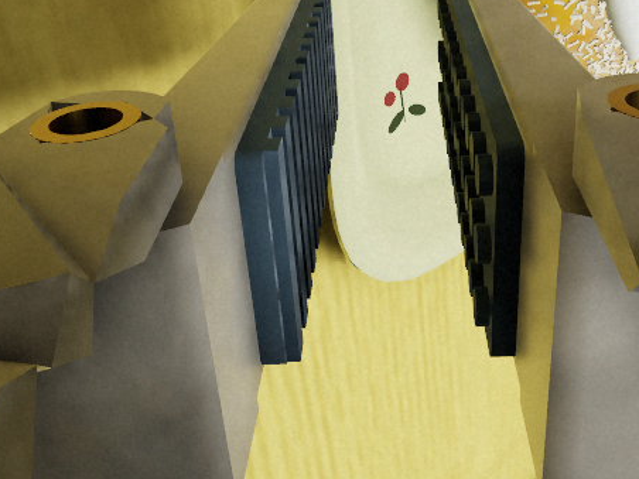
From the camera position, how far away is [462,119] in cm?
6.5

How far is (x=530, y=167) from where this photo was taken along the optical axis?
0.160 feet

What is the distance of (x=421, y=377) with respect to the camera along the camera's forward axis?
21.9 centimetres

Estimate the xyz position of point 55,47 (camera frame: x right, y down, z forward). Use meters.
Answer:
(-0.039, -0.029, 0.114)

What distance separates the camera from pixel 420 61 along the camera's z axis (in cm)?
16.5

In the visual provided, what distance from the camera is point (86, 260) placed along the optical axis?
0.033 meters

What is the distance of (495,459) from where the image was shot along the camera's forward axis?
273 mm

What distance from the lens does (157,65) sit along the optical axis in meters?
0.126

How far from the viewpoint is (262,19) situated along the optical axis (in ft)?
0.263

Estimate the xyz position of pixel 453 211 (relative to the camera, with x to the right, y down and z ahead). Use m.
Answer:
(0.033, -0.007, 0.180)

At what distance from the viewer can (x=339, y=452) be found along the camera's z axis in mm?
204

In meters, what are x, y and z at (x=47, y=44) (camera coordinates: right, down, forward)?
(-0.040, -0.029, 0.113)
